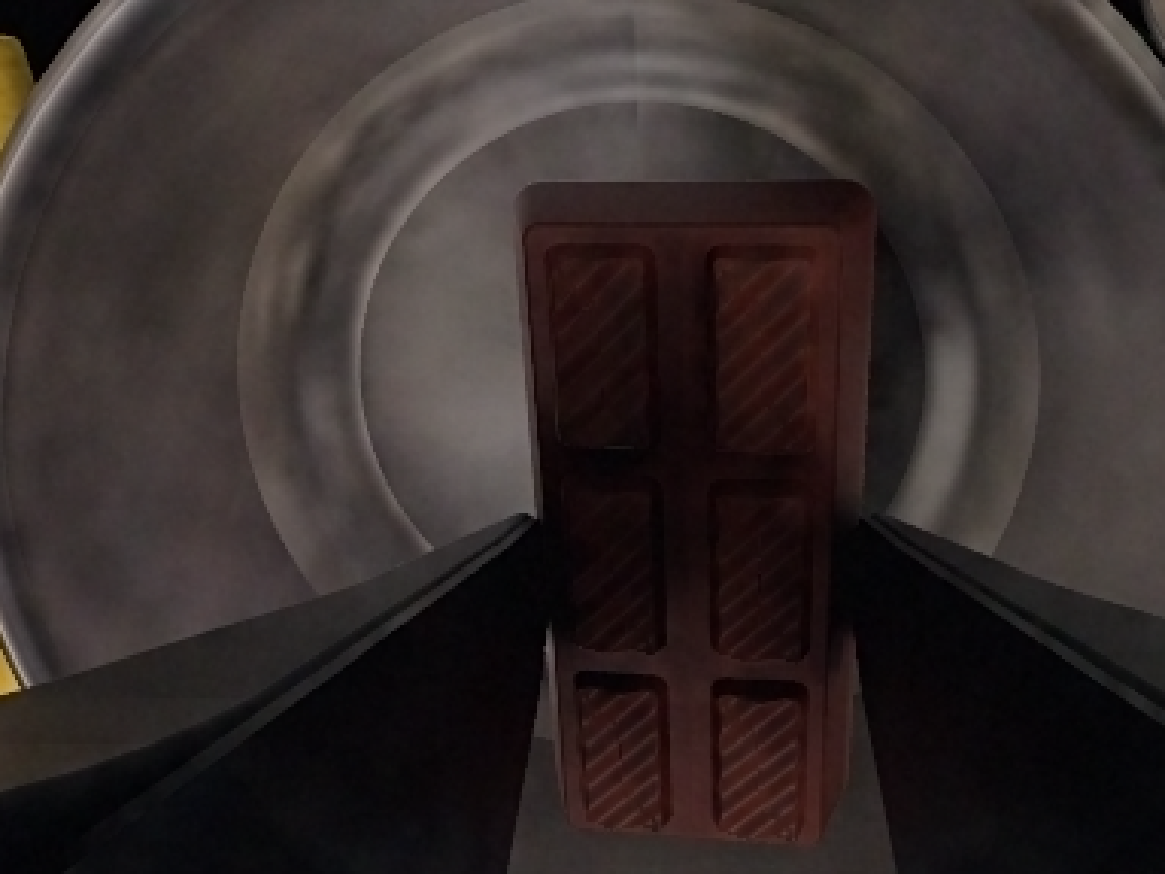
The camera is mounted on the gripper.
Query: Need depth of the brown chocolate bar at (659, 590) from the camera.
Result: 9.8 centimetres
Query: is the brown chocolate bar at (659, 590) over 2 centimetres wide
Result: yes
